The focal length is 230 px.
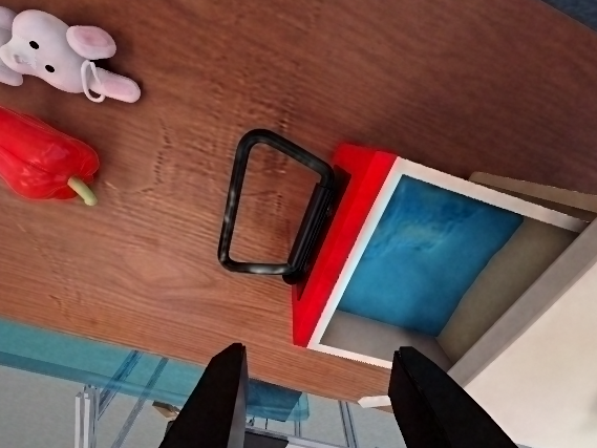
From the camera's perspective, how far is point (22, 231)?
0.627 feet

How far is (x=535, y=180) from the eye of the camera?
194 mm

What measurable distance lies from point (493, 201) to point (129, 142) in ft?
0.75

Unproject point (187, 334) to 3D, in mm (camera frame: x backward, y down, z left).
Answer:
(-240, 119, 121)

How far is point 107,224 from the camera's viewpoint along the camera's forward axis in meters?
0.19

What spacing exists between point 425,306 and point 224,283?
171mm

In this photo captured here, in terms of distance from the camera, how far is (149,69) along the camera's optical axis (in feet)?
0.50

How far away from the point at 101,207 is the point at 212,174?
101 mm

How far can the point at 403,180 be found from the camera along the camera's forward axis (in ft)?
0.48

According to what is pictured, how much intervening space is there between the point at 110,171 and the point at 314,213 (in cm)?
16.6

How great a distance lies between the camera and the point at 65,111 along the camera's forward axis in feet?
0.53

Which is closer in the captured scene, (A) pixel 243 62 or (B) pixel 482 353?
(B) pixel 482 353

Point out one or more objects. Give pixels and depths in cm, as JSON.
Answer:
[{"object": "bell pepper", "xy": [11, 153], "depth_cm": 12.9}, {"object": "drawer", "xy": [314, 280], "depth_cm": 12.8}, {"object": "plush animal", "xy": [40, 42], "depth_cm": 12.2}]

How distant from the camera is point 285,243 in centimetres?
20.5

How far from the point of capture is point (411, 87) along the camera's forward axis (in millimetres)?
165

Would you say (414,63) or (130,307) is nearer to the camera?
(414,63)

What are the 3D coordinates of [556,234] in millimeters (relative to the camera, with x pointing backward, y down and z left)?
(-129, 6, -137)

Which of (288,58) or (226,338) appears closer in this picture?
(288,58)
